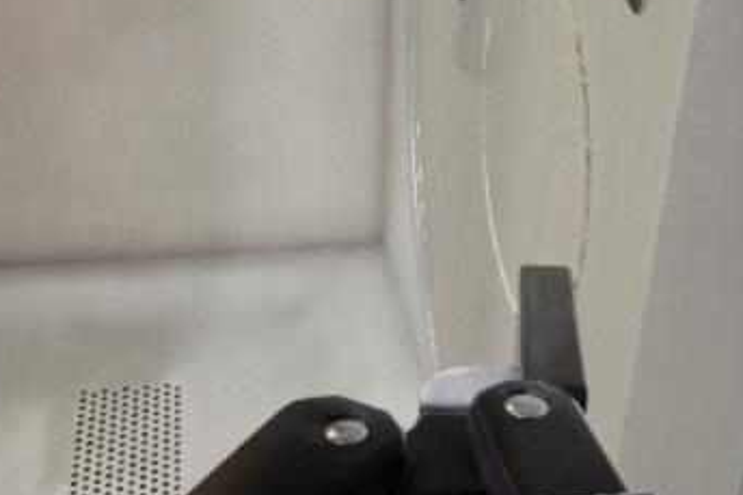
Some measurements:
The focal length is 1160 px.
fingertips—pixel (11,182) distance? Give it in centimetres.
Approx. 36.9 cm.

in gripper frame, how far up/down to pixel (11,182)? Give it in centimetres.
Down 8.1 cm.

